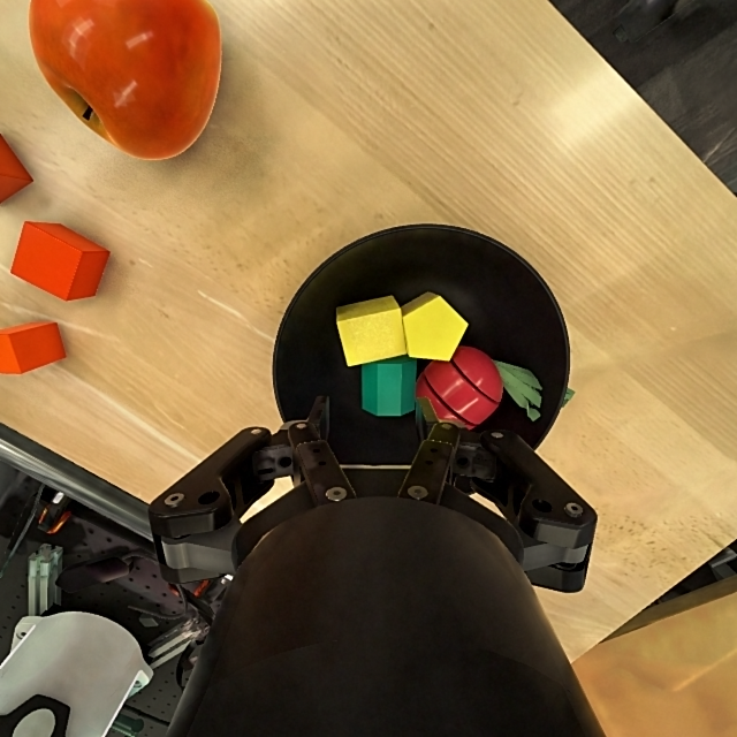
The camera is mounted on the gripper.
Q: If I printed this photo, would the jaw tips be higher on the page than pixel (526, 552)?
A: Yes.
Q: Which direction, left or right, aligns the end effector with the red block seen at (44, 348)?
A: Left.
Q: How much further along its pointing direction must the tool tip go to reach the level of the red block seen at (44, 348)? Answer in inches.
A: 2.2 inches.
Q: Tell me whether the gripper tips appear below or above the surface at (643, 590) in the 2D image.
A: Above.
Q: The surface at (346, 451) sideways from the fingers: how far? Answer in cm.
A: 1.8 centimetres left.
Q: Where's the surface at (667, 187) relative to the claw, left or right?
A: Right.
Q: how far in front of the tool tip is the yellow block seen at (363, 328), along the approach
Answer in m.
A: 0.025 metres.
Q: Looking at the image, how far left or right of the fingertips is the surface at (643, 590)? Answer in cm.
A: 25.5 centimetres right.
